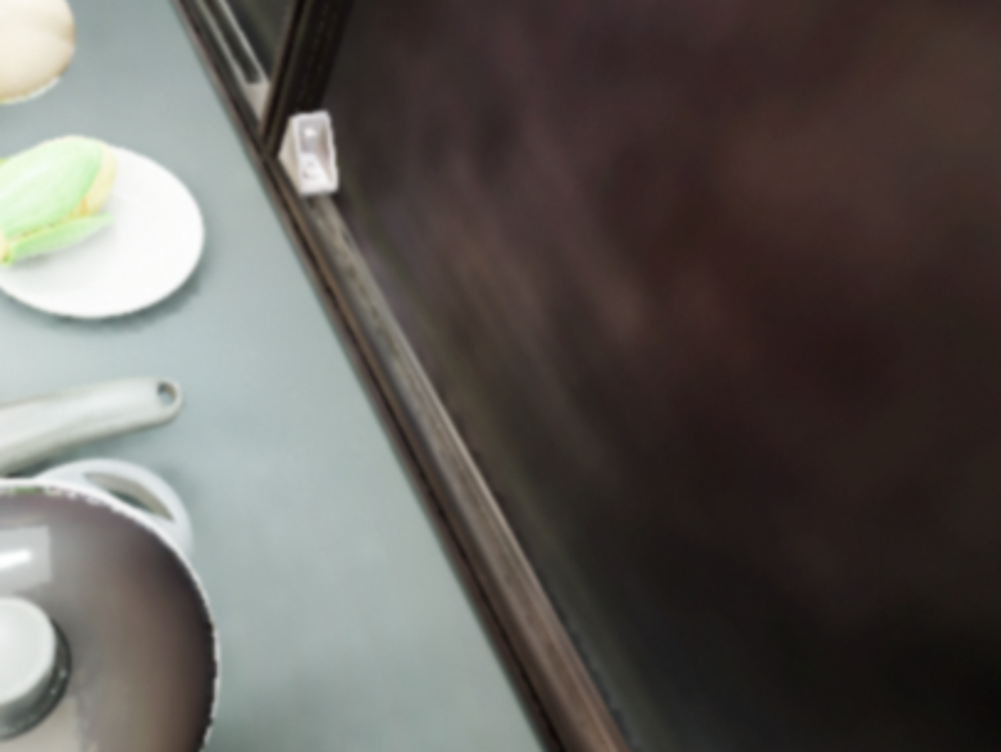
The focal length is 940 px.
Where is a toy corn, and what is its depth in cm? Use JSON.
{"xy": [50, 176], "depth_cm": 38.4}
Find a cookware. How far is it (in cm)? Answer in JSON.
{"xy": [102, 477], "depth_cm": 31.3}
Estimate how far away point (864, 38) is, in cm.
21.5
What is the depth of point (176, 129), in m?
0.49
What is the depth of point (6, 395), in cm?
37.0
